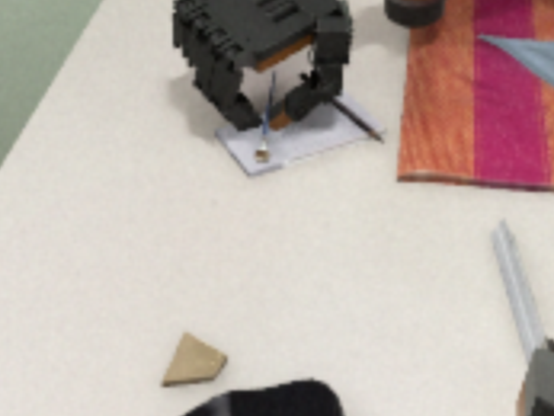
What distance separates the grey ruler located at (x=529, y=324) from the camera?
89 centimetres
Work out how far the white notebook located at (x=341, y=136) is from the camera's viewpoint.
115 centimetres
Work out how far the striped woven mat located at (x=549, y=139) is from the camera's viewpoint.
114 centimetres
